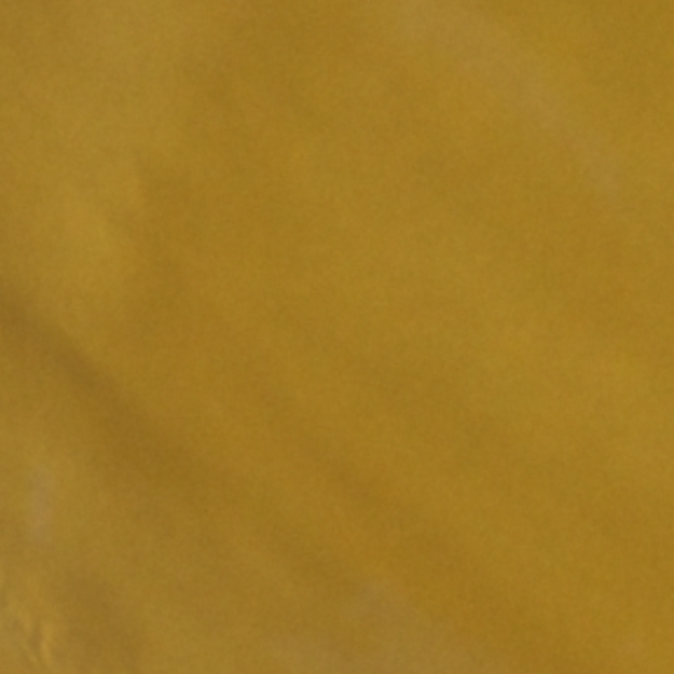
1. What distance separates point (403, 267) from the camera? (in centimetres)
32.9 cm
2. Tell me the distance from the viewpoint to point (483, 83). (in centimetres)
28.7 cm
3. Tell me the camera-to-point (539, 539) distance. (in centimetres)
35.7 cm
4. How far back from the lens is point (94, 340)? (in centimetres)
41.2 cm
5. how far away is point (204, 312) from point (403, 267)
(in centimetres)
5.3 cm
